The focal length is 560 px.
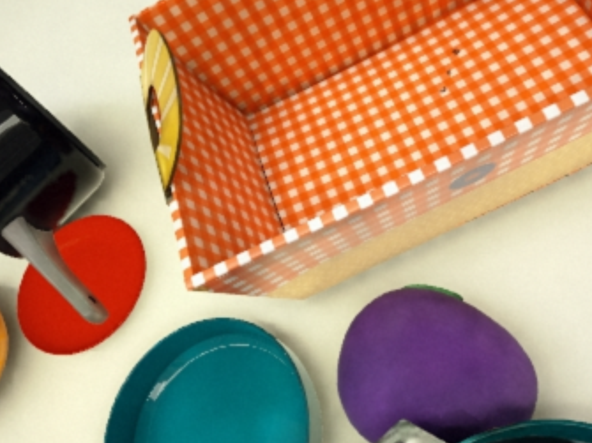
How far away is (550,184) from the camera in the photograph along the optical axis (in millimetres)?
287

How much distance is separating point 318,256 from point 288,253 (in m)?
0.029

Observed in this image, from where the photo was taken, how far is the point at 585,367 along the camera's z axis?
0.244 metres

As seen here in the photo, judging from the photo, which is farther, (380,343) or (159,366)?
(159,366)

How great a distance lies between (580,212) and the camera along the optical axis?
0.275 meters

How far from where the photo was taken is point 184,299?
342 mm

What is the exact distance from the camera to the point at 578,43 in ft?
0.993

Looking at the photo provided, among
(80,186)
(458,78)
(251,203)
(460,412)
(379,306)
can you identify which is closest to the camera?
(460,412)

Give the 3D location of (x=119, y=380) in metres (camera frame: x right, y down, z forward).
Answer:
(-0.104, 0.094, 0.335)

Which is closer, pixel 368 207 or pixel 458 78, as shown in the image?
pixel 368 207

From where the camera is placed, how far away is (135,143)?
1.372 feet

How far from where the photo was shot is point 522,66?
31.1 cm

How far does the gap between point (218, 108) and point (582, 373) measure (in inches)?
9.54

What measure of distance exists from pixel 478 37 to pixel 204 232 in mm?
207

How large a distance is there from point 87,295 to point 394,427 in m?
0.226

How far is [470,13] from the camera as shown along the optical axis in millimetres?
344

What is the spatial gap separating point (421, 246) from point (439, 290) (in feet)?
0.174

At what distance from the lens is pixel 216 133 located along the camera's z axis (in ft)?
1.041

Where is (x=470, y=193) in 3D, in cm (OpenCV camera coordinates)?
(8.0, -1.3, 25.1)

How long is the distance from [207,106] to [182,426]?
18.0 cm

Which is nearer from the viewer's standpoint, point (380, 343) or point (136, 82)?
point (380, 343)

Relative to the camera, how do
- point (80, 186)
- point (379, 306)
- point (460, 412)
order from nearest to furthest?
1. point (460, 412)
2. point (379, 306)
3. point (80, 186)

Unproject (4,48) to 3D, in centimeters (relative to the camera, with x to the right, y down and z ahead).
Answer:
(-27.5, -16.3, 54.2)
